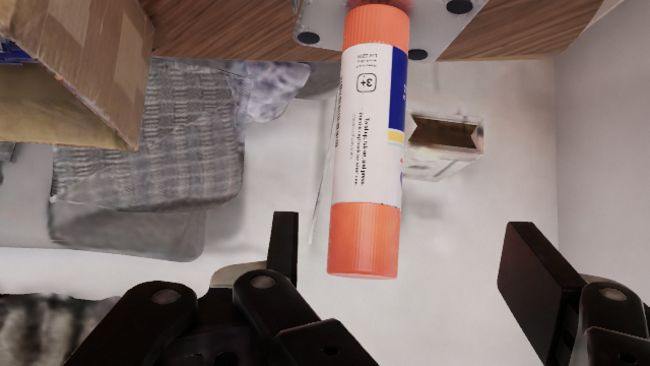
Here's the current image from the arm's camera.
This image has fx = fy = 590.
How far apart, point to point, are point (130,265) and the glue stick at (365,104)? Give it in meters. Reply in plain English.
Measured point to point, point (130,265) and the glue stick at (365,104) are 1.95 m apart.
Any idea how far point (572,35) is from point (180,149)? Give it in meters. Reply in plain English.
The straight-line distance between point (572,35) and point (180,149) is 1.20 m.
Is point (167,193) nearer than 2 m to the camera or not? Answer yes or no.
Yes.
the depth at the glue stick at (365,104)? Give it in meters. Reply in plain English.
The picture puts the glue stick at (365,104) at a depth of 0.22 m.
